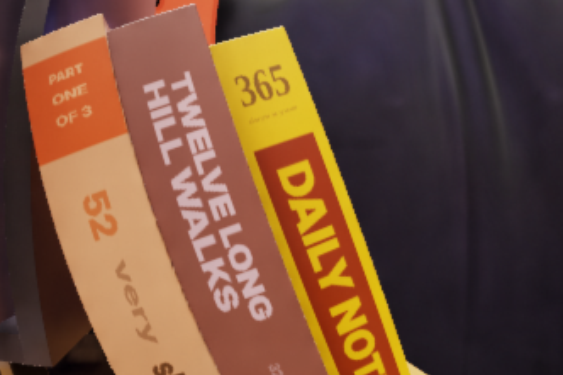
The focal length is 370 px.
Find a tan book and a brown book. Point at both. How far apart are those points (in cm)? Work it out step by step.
Tan book: pixel (99, 231), depth ≈ 11.8 cm
Brown book: pixel (211, 243), depth ≈ 12.7 cm
Gap in the image plane ≈ 4.1 cm
Depth gap = 12.7 - 11.8 = 0.9 cm
Distance = sqrt(gap in the image plane^2 + depth gap^2) = sqrt(4.1^2 + 0.9^2) = 4.2 cm
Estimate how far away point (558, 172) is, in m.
0.565
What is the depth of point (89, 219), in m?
0.118
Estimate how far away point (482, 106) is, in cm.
70.5
